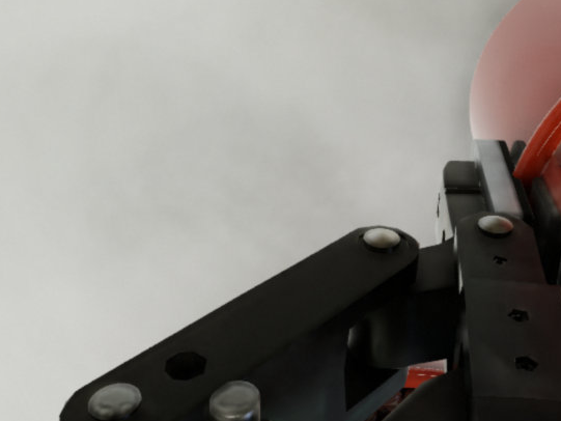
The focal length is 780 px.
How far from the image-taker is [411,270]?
0.114 meters

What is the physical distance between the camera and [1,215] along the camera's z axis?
0.944ft

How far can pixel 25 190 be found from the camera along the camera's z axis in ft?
0.925

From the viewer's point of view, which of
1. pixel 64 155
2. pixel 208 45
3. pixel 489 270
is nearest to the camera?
pixel 489 270

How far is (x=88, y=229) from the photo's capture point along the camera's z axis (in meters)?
0.287

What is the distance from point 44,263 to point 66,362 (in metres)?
0.045

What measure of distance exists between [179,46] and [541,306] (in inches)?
7.15

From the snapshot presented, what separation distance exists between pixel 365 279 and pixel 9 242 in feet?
0.703

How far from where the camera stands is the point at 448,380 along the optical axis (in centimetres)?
9.2

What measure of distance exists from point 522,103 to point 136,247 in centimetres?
16.6

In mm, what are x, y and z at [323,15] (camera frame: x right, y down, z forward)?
(13, -61, 241)

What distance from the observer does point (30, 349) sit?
0.315m

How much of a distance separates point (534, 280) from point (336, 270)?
0.091ft

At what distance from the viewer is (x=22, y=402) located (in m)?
0.329

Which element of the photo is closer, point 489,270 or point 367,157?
point 489,270

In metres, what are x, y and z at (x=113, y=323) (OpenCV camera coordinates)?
(-0.063, 0.043, 0.305)

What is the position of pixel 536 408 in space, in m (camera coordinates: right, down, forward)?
(0.025, 0.019, 0.074)

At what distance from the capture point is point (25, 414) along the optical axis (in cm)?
33.1

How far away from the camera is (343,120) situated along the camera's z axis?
0.257m

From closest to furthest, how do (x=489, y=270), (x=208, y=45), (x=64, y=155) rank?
(x=489, y=270) → (x=208, y=45) → (x=64, y=155)

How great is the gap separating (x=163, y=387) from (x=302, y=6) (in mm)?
174

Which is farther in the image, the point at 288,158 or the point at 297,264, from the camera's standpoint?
the point at 288,158
